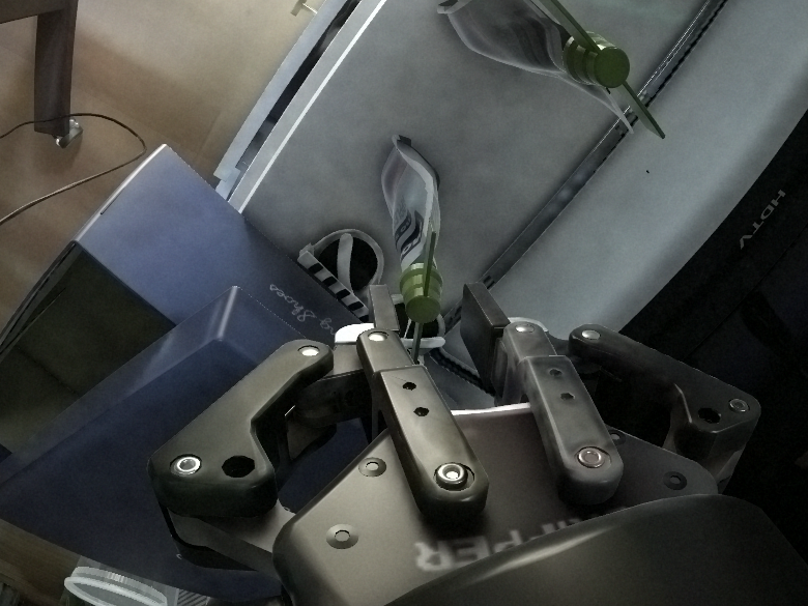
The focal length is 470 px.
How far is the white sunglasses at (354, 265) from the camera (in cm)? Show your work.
True size: about 4.0 cm
Endpoints: (331, 290), (375, 243)
Apparent size = sqrt((375 - 331)^2 + (290 - 243)^2) = 64 px
Distance = focal length * true size / apparent size = 470 * 4.0 / 64 = 29.4 cm
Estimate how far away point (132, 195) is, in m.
0.210
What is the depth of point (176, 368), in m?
0.154
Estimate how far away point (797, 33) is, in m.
0.217
